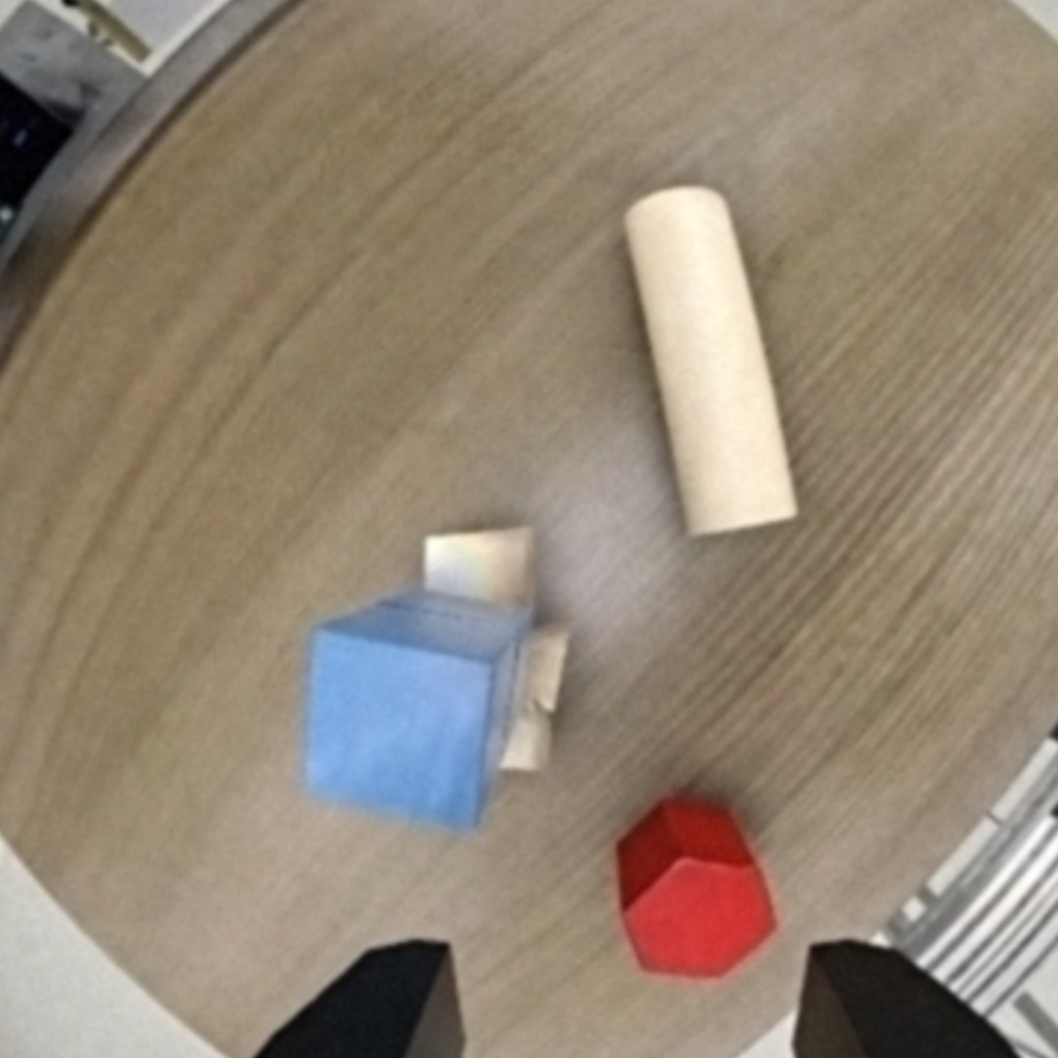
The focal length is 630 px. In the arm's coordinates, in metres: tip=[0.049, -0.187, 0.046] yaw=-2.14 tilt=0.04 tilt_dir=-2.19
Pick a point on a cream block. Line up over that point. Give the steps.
Cream block: at (511, 561)
Where the gripper would land: (609, 764)
Offset right in the image ≈ -0.024 m
Offset up in the image ≈ 0.064 m
Image right, in the arm's axes = (cos(yaw), sin(yaw)) = (cos(-2.14), sin(-2.14)) = (-0.539, -0.842)
Image up, in the arm's axes = (-sin(yaw), cos(yaw)) = (0.842, -0.539)
Move = offset right * image right + offset up * image up = -0.024 * (-0.539, -0.842) + 0.064 * (0.842, -0.539) = (0.067, -0.014) m
Target = tip + move = (0.049, -0.187) + (0.067, -0.014) = (0.116, -0.201) m
Distance to move = sqrt(0.067^2 + (-0.014)^2) = 0.068 m
Lined up before the move (within 0.02 m)? 0.068 >= 0.02, so no
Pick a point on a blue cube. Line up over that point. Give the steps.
Blue cube: at (416, 718)
Where the gripper would land: (609, 764)
Offset right in the image ≈ -0.032 m
Offset up in the image ≈ 0.042 m
Image right, in the arm's axes = (cos(yaw), sin(yaw)) = (cos(-2.14), sin(-2.14)) = (-0.539, -0.842)
Image up, in the arm's axes = (-sin(yaw), cos(yaw)) = (0.842, -0.539)
Move = offset right * image right + offset up * image up = -0.032 * (-0.539, -0.842) + 0.042 * (0.842, -0.539) = (0.053, 0.004) m
Target = tip + move = (0.049, -0.187) + (0.053, 0.004) = (0.102, -0.183) m
Distance to move = sqrt(0.053^2 + 0.004^2) = 0.053 m
Lined up before the move (within 0.02 m)? 0.053 >= 0.02, so no
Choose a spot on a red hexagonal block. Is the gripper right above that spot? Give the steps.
Red hexagonal block: at (703, 923)
Where the gripper would land: (609, 764)
Offset right in the image ≈ 0.024 m
Offset up in the image ≈ -0.032 m
Image right, in the arm's axes = (cos(yaw), sin(yaw)) = (cos(-2.14), sin(-2.14)) = (-0.539, -0.842)
Image up, in the arm's axes = (-sin(yaw), cos(yaw)) = (0.842, -0.539)
Move = offset right * image right + offset up * image up = 0.024 * (-0.539, -0.842) + (-0.032) * (0.842, -0.539) = (-0.040, -0.003) m
Target = tip + move = (0.049, -0.187) + (-0.040, -0.003) = (0.009, -0.190) m
Distance to move = sqrt((-0.040)^2 + (-0.003)^2) = 0.040 m
Lined up (within 0.02 m)? 0.040 >= 0.02, so no
